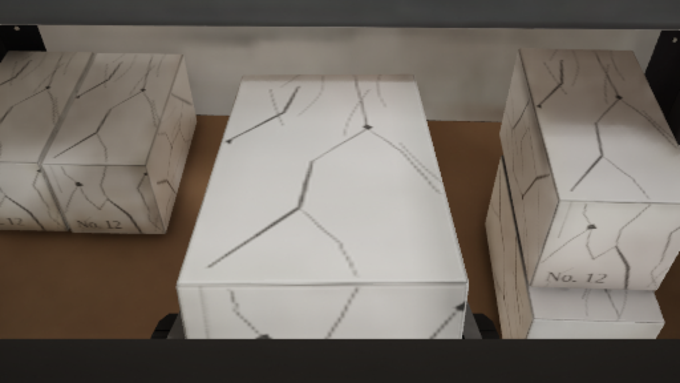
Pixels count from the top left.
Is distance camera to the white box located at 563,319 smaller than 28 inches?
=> Yes.
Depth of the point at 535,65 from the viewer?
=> 43 centimeters.
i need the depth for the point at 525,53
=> 44 centimeters.
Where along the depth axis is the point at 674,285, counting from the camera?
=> 49 centimeters.
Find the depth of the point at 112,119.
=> 51 centimeters.
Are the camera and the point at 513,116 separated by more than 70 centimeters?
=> No.
